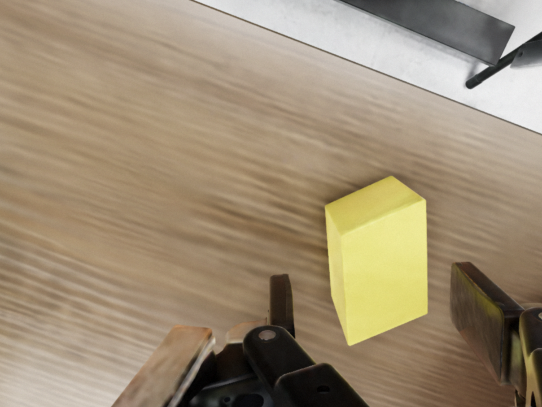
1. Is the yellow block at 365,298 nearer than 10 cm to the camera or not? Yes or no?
No
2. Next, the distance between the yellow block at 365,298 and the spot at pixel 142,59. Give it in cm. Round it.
11 cm
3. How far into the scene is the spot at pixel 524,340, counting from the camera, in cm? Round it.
11 cm
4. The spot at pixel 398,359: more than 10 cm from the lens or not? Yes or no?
Yes
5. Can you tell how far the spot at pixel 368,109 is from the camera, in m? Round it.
0.18 m
